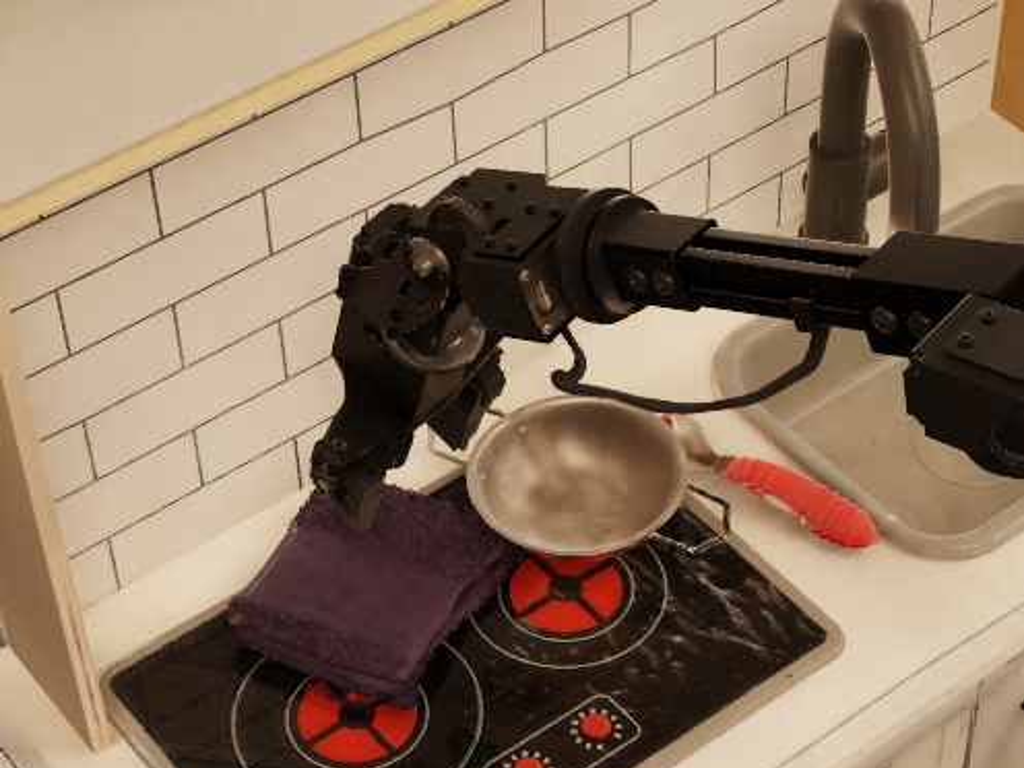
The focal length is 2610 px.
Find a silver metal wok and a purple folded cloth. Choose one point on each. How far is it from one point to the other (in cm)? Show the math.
Silver metal wok: at (620, 467), depth ≈ 122.5 cm
Purple folded cloth: at (403, 608), depth ≈ 114.4 cm
Difference in the image plane ≈ 11.1 cm
Depth difference = 122.5 − 114.4 = 8.1 cm
Straight-line distance = √(difference in the image plane² + depth difference²) = √(11.1² + 8.1²) = 13.7 cm
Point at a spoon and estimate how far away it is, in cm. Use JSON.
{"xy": [764, 473], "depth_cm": 121.3}
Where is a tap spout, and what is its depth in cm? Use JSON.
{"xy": [841, 77], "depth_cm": 126.0}
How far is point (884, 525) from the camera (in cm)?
120.7
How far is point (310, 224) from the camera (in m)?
1.125
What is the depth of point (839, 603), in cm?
118.1
